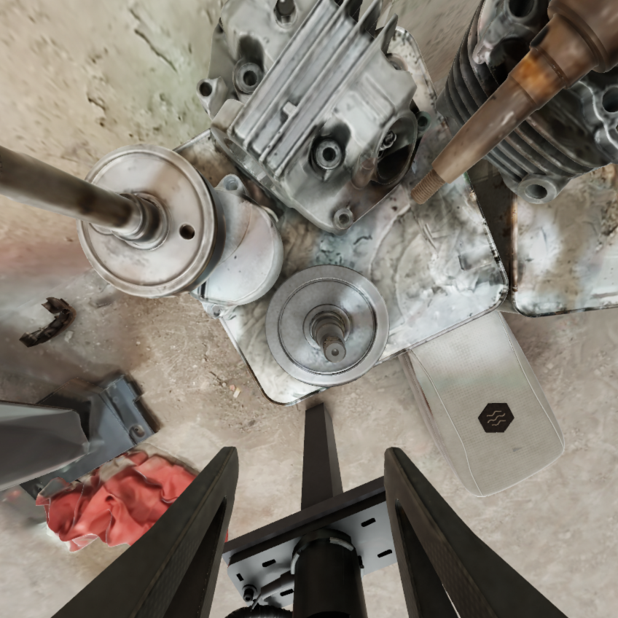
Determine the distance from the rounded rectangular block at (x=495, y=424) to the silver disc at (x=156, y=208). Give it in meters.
0.525

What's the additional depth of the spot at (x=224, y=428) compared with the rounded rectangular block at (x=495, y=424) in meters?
0.122

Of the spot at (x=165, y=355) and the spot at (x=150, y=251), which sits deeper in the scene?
spot at (x=165, y=355)

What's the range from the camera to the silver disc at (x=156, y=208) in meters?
0.157

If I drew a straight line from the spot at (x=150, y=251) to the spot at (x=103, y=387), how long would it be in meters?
0.511

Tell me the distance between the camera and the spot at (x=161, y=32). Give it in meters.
0.192

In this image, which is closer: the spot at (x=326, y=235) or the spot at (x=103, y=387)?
spot at (x=326, y=235)

